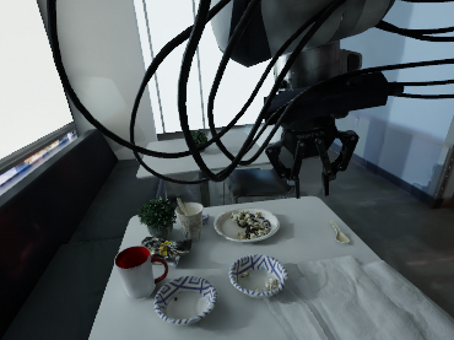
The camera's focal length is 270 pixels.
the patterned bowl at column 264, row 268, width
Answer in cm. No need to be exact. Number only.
15
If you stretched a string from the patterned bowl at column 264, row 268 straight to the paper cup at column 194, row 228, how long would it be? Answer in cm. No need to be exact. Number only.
25
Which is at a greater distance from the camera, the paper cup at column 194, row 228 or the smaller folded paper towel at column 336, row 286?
paper cup
